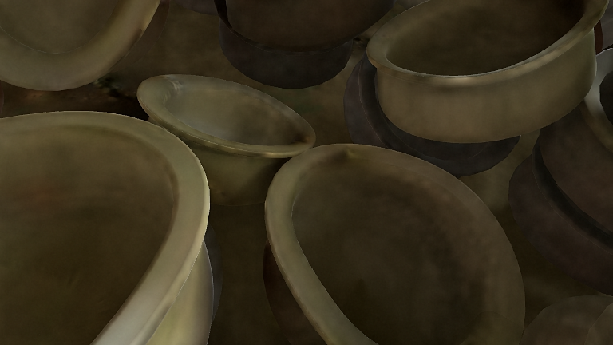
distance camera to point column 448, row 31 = 24.4 centimetres
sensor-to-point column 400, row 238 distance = 23.4 centimetres
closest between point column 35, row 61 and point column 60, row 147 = Point column 60, row 147
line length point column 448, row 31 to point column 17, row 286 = 29.7 centimetres
